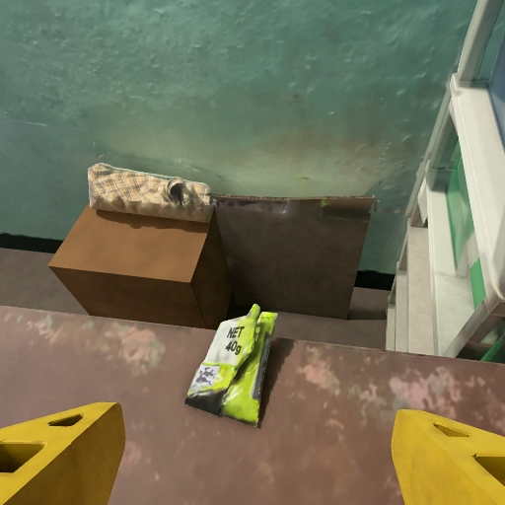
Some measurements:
> What's the straight distance from the thin upright panel seen at 267,268 over to the green packet seen at 209,396?
roughly 662 mm
> I need the length of the checked cloth seen at 195,203.
roughly 282 mm
> What's the depth to the checked cloth seen at 195,203?
roughly 795 mm
